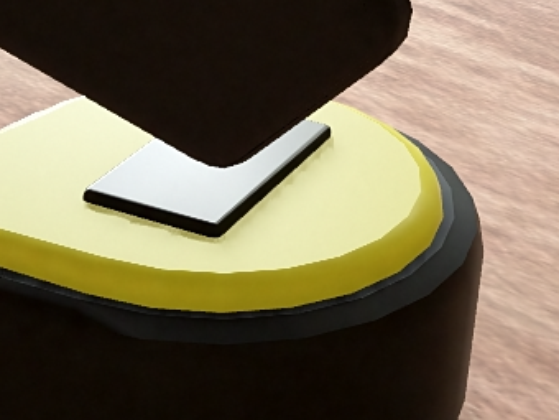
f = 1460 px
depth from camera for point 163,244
16.2 cm
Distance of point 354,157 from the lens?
18.4 cm
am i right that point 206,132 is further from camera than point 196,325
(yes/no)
no
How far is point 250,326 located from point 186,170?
2.7 cm
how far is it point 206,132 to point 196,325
7.9 cm
